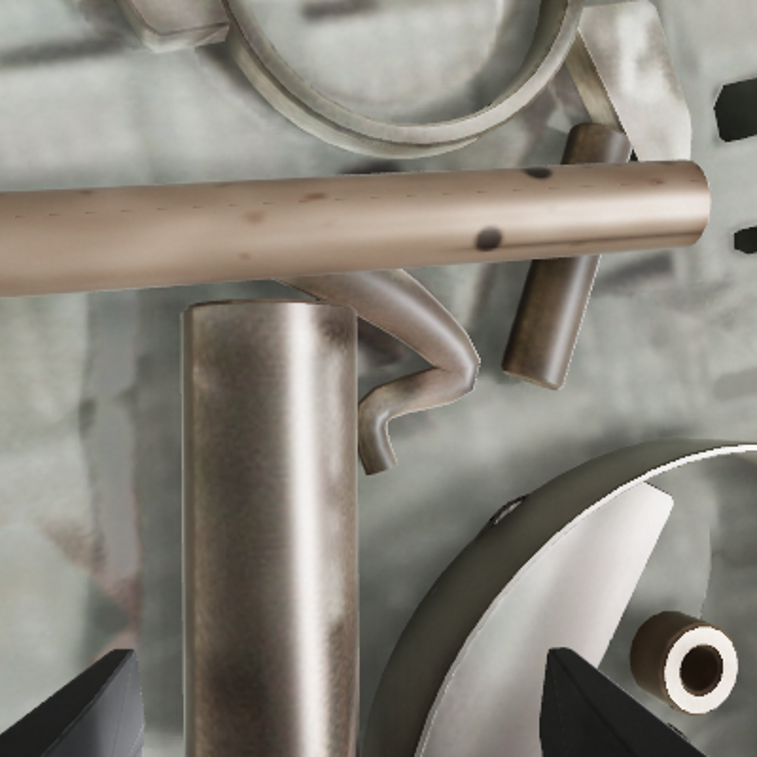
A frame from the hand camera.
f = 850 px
### Quick check: the brown metallic cylinder at [237, 542] or the small hollow cylinder at [678, 665], which is closer to the claw?
brown metallic cylinder

### Depth estimate for the small brown rod at [534, 349], please. Give it in cm. Just the number.
19.7

### offset fingertips→the long brown metal rod at [279, 222], gripper frame, all three axes
Give it in cm. Just the number. Positive means left and up and forward.
1.3, 4.4, 7.6

### Please state the horizontal and vertical adjustment that aligns the gripper's axis with the small brown rod at [534, 349]. Give it in cm. Just the number. Positive means left and up.
-4.4, 1.0

### gripper to the spot at pixel [273, 294] move?? left right up down fwd back
Give it in cm. Just the number. Use signs: + is left and up and forward.
1.8, 2.0, 11.0

